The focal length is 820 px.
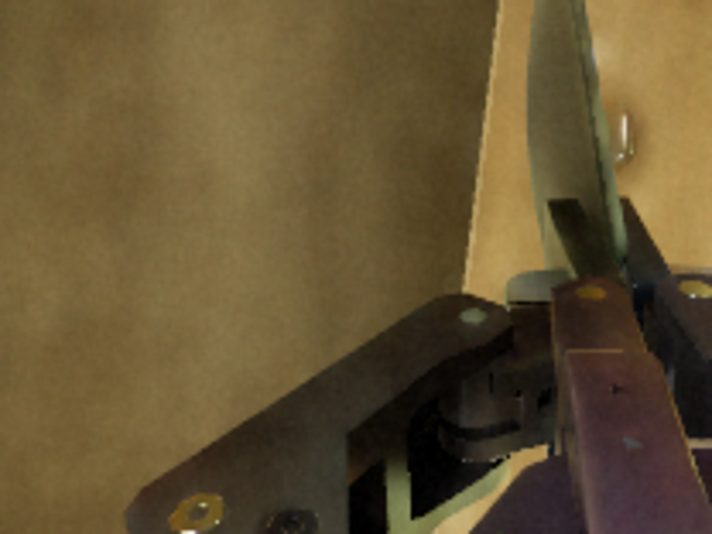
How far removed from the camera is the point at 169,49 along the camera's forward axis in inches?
19.60

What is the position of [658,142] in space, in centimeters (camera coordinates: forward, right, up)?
(27.2, 10.6, 4.4)

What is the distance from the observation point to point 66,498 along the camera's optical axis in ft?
1.688

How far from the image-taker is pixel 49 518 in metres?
0.511

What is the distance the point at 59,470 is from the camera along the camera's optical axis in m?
0.509

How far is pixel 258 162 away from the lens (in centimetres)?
54.2

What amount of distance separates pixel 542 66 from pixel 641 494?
5.33 inches

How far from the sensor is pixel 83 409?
51.0cm

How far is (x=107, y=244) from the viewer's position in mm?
500

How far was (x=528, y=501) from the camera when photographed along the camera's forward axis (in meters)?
0.088

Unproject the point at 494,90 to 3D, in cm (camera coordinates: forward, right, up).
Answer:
(34.2, 6.1, 7.7)

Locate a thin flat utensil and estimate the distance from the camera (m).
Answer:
(573, 172), 0.162 m

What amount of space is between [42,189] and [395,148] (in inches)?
9.54
